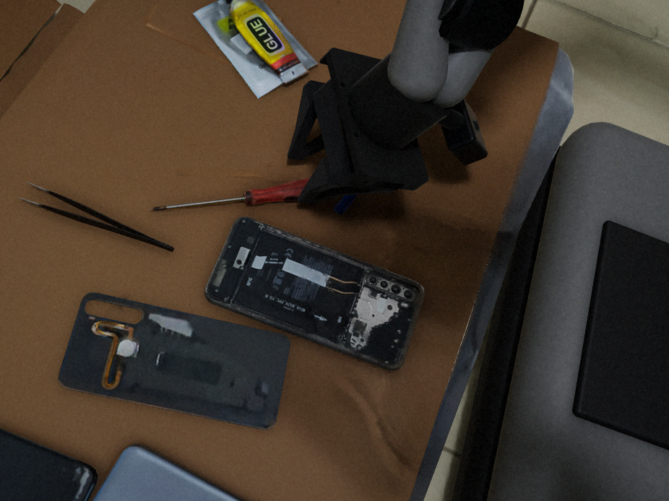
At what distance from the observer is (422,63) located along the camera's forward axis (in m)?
0.500

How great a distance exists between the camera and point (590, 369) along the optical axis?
70.3 centimetres

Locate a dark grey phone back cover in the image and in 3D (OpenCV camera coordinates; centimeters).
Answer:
[250, 371], at (-6.1, 8.8, 58.2)

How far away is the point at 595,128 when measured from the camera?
2.724 feet

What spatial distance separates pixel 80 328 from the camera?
1.862 feet

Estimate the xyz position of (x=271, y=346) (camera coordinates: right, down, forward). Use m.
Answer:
(-0.047, 0.071, 0.592)

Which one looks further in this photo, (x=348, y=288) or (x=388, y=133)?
(x=348, y=288)

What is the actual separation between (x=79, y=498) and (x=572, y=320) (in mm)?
447

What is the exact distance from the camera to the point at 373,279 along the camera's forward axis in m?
0.624

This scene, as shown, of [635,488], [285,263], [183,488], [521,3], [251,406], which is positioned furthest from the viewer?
[635,488]

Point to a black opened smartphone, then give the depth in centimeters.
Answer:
(244, 285), 60.0 centimeters

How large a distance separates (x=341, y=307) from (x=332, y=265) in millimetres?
35

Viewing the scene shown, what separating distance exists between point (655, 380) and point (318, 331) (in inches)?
12.76

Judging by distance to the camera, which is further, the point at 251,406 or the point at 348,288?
the point at 348,288

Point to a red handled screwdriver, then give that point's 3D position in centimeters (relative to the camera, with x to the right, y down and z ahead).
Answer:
(272, 194), at (-4.9, -4.4, 63.1)

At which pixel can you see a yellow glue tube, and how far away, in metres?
[288, 68], 0.684 metres

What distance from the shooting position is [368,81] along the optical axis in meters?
0.538

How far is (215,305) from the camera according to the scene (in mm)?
595

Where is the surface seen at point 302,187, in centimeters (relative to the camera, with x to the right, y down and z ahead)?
(-2.6, -5.0, 63.4)

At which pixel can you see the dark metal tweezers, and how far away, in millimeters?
(132,232), 601 millimeters

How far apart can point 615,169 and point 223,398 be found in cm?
46.9

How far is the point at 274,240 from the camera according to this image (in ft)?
2.034
